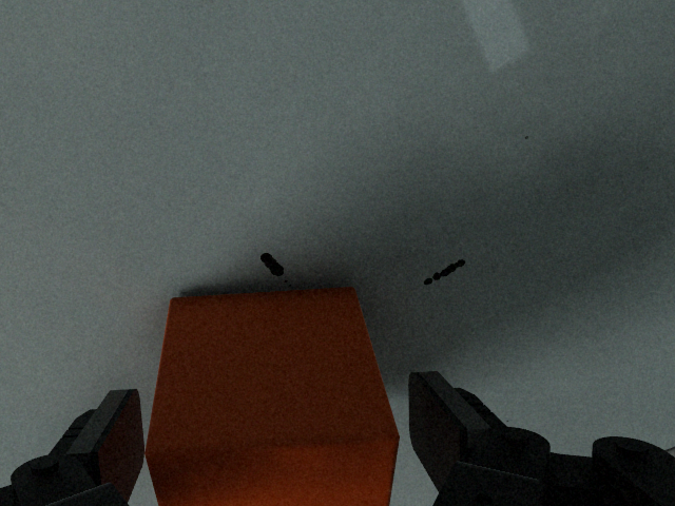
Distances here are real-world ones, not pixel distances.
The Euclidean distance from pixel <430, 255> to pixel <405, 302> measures 0.016m.
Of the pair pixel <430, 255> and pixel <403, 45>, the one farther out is pixel <430, 255>.
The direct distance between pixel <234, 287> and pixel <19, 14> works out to 0.079m.
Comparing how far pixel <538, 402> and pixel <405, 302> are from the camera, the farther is pixel <538, 402>.
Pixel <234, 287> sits 0.143m from the camera.
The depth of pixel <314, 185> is 0.131m.
